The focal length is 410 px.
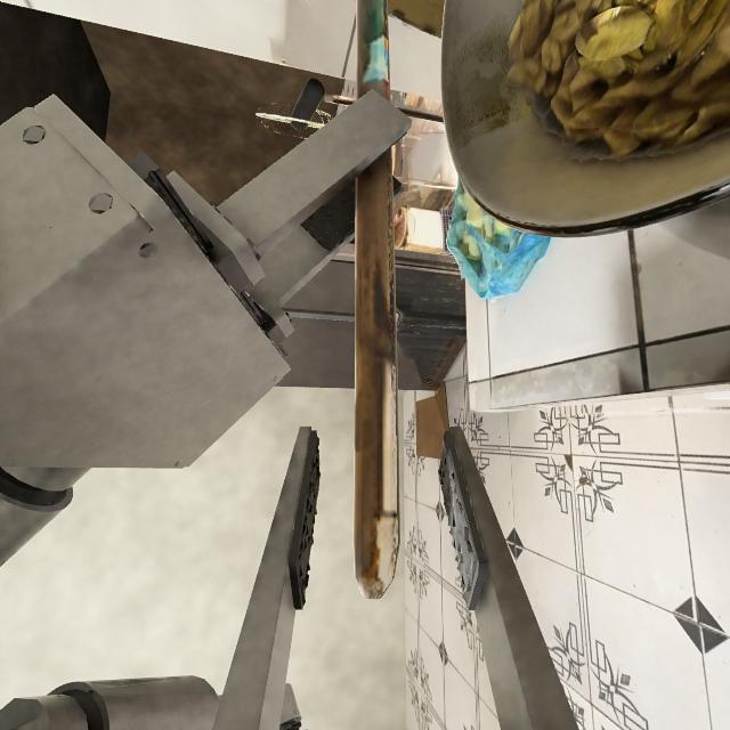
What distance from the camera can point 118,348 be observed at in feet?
0.390

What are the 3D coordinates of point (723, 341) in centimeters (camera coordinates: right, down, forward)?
(32.6, -2.1, 37.5)

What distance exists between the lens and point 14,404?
10.5cm

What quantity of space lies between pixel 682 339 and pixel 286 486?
45.0cm

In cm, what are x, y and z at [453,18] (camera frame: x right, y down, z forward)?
(9.9, -38.7, 46.2)

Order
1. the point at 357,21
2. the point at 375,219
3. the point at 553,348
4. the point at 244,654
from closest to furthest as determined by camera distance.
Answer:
the point at 244,654 → the point at 375,219 → the point at 357,21 → the point at 553,348

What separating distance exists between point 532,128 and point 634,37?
118 millimetres

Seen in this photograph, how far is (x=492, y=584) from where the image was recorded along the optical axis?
98 millimetres

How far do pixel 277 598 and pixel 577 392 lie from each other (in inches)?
21.26

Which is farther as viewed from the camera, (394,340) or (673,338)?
(673,338)

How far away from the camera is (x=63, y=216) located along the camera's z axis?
9.2 cm

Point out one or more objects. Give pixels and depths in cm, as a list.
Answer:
- large pan (613,195): 26.4 cm
- long wooden spatula (380,316): 16.0 cm
- banana chip (606,34): 30.2 cm

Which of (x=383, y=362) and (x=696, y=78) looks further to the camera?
(x=696, y=78)

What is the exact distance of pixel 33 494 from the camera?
15.7 cm

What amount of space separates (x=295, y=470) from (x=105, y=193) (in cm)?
8.8

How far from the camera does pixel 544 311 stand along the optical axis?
0.613 m

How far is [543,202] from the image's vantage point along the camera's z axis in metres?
0.317

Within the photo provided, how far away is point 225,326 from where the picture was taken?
156 mm
